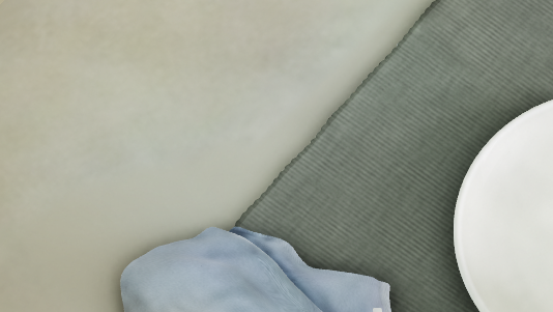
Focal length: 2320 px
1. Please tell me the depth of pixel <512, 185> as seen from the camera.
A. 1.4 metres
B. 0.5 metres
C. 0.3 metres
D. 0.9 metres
A.
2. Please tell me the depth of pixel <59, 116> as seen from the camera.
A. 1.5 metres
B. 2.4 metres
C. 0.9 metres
A.
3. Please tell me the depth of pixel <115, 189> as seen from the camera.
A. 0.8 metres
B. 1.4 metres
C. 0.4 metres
B.
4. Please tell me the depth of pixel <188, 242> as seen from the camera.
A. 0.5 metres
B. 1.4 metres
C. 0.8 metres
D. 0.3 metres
B.
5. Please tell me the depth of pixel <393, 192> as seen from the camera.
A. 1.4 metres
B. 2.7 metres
A.
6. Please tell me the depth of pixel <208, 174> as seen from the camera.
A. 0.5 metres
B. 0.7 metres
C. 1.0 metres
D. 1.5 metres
D.
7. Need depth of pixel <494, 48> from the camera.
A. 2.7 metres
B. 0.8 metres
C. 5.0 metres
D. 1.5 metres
D.
